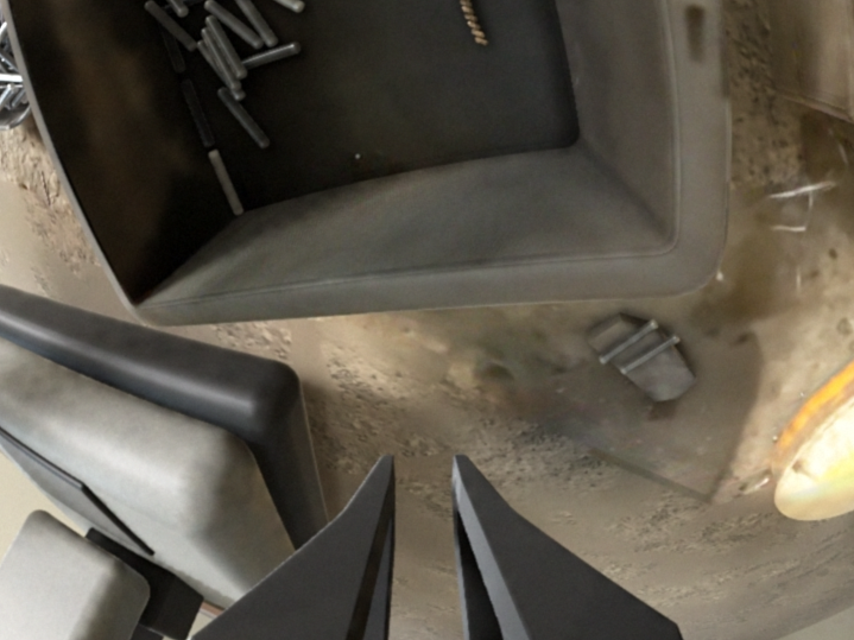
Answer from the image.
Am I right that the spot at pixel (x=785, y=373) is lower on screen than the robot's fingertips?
no

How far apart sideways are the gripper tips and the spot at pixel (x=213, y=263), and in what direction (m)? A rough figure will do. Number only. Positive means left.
+0.12

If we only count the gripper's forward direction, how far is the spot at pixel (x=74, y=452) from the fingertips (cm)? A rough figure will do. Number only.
10

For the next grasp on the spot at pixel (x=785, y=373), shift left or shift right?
right

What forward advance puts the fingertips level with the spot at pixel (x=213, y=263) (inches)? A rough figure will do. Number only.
6

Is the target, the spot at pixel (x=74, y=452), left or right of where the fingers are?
left

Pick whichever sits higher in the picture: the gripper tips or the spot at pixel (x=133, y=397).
the spot at pixel (x=133, y=397)

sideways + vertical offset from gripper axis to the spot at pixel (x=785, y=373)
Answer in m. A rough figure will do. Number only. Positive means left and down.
(-0.34, +0.08)

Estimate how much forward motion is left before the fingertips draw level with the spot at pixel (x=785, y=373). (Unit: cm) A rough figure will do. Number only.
16

